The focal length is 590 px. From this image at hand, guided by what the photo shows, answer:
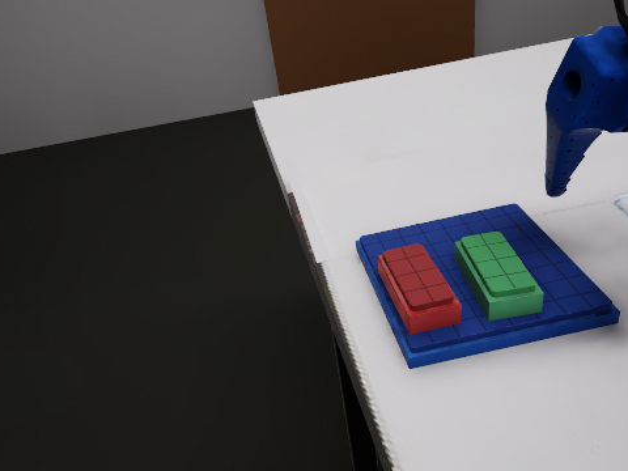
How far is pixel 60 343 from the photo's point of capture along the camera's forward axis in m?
1.53

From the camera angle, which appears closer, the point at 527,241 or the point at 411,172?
the point at 527,241

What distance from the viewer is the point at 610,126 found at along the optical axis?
296 mm

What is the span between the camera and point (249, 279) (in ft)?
5.44

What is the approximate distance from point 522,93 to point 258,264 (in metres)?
1.15

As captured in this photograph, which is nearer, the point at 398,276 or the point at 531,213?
the point at 398,276

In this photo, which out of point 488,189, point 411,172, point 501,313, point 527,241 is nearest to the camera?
point 501,313

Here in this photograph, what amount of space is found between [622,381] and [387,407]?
0.412ft

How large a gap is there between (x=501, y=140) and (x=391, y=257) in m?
0.25

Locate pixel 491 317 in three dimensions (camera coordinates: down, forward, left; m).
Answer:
(0.048, 0.356, -0.105)

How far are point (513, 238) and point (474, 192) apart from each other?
92 millimetres

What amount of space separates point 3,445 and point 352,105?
1.12 metres

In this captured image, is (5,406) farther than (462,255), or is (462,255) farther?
(5,406)

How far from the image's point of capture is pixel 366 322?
1.280 ft

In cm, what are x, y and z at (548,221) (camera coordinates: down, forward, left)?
(-1.0, 45.7, -17.7)

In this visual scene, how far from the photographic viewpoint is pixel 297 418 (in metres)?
1.24

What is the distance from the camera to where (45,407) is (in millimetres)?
1348

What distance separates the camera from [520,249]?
1.346 feet

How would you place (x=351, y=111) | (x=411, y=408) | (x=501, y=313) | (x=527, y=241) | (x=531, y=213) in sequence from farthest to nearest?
(x=351, y=111)
(x=531, y=213)
(x=527, y=241)
(x=501, y=313)
(x=411, y=408)

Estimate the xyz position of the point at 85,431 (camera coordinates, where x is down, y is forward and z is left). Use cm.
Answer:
(43.3, 127.6, 50.5)

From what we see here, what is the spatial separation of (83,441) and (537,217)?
1.14 metres

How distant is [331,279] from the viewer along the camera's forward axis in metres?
0.43

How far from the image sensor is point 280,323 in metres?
1.49
